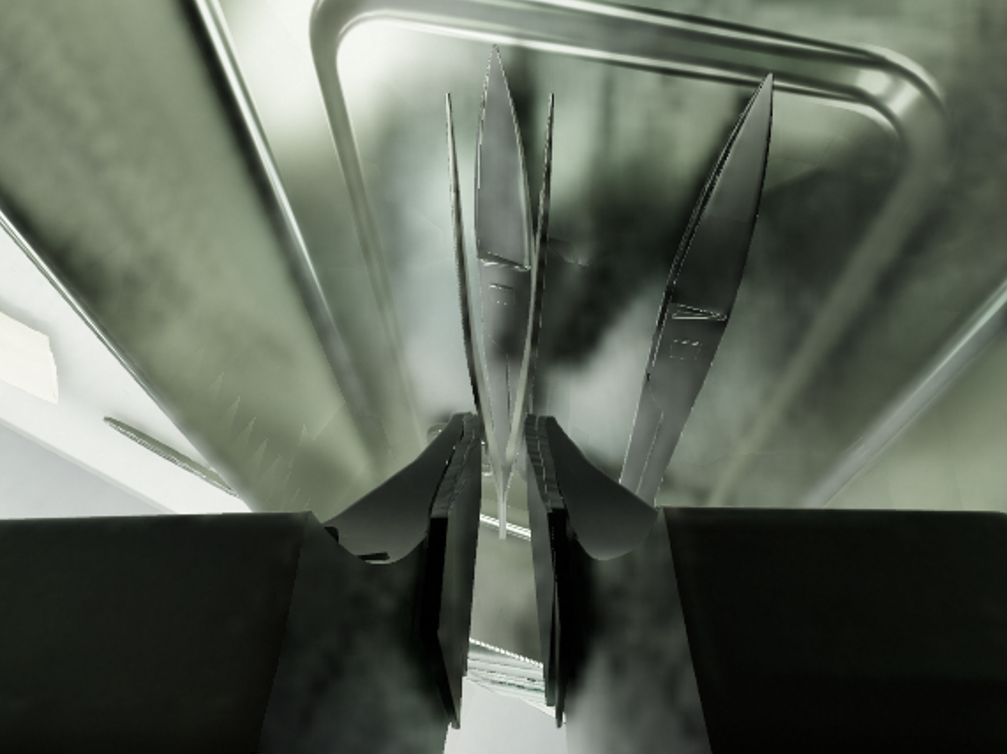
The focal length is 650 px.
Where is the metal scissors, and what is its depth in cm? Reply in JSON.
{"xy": [715, 240], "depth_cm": 9.9}
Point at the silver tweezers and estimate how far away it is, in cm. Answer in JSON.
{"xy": [485, 427], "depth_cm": 13.3}
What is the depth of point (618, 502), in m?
0.089
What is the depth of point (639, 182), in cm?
10.0
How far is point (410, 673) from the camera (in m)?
0.077
